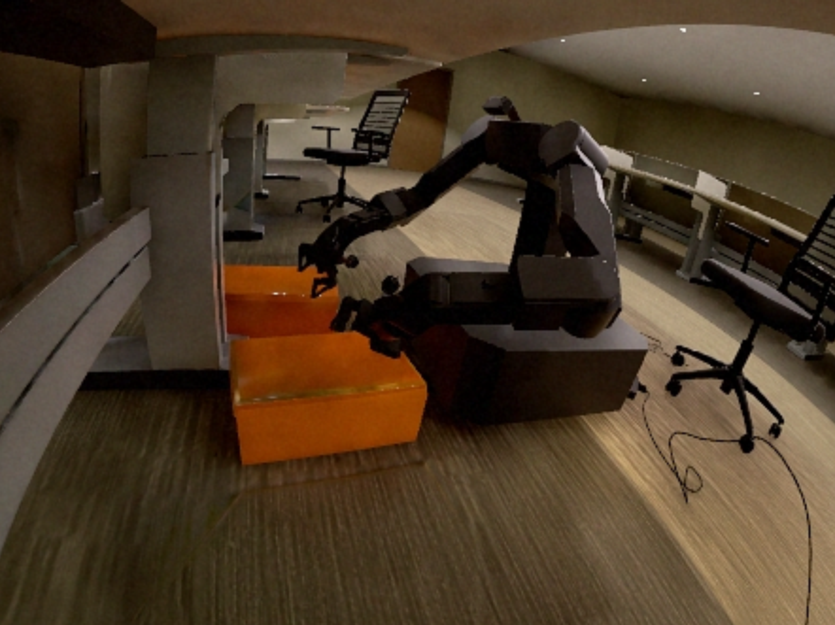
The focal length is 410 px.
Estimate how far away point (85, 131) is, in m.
0.697
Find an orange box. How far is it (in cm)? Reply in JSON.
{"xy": [312, 437], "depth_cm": 83.0}
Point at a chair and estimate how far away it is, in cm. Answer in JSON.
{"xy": [805, 306], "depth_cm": 91.2}
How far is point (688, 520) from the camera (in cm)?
73.8
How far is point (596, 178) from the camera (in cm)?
63.5
